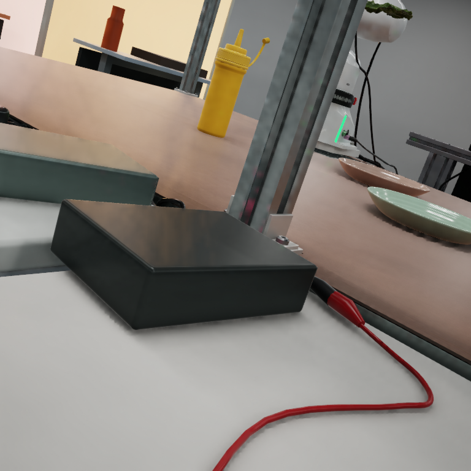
real distance the green lettuce leaf @ (387,7) to the light green plate @ (414,215) (cm): 51.6
approx. length of the yellow sauce bottle @ (229,83) (cm): 13.8
the green lettuce leaf @ (387,7) vs the light green plate @ (414,215) nearer camera: light green plate
